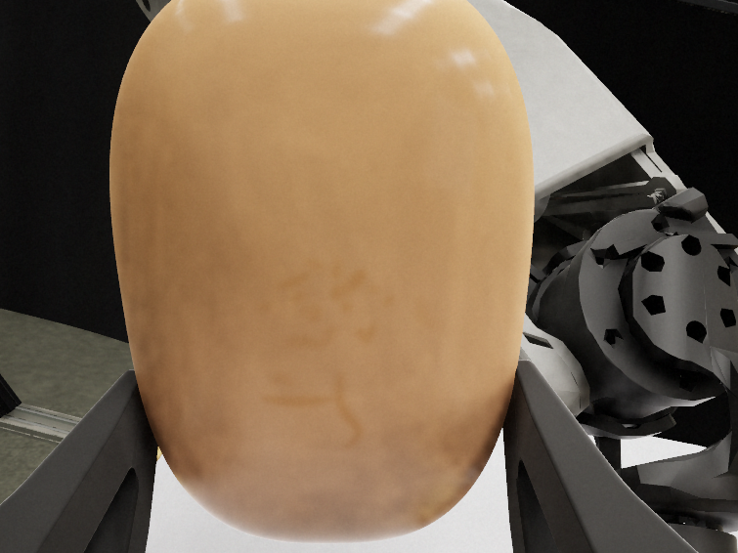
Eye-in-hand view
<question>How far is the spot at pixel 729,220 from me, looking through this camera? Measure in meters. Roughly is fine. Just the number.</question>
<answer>1.74</answer>
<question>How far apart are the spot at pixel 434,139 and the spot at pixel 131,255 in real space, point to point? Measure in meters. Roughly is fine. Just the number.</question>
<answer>0.04</answer>
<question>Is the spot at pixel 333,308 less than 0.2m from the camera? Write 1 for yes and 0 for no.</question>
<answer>1</answer>
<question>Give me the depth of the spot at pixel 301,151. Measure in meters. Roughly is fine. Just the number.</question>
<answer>0.10</answer>
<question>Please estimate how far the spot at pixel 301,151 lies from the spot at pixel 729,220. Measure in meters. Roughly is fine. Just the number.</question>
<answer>1.81</answer>
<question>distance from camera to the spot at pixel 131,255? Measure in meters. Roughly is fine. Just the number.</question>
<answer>0.11</answer>
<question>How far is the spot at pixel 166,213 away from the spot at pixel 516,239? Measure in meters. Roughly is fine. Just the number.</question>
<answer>0.05</answer>
